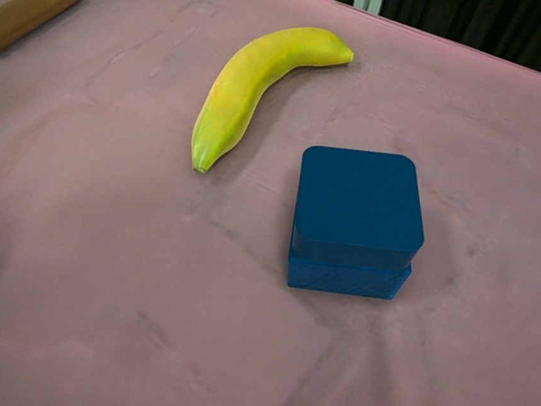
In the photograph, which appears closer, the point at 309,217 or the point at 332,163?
the point at 309,217

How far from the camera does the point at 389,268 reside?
193 mm

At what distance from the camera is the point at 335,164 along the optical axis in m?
0.207

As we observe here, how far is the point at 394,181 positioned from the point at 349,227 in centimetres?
4.1

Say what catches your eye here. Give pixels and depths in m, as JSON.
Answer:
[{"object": "blue box", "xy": [358, 234], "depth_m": 0.182}, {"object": "yellow banana", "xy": [217, 117], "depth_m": 0.266}]

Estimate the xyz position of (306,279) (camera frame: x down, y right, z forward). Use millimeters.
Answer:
(44, 21, 216)

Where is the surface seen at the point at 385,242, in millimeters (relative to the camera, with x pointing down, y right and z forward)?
(19, 56, 179)

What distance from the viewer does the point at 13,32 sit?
356mm

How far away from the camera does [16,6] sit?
356mm

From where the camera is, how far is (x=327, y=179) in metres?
0.201

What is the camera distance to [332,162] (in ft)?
0.683

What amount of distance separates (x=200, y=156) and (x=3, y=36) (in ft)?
0.808

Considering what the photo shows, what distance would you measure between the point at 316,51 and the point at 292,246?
0.667 feet

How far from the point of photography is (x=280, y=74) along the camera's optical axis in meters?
0.324

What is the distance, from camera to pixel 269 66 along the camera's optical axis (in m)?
0.304

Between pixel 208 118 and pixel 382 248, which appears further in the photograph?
pixel 208 118

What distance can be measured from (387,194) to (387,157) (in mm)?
27

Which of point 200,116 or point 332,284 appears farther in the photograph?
point 200,116
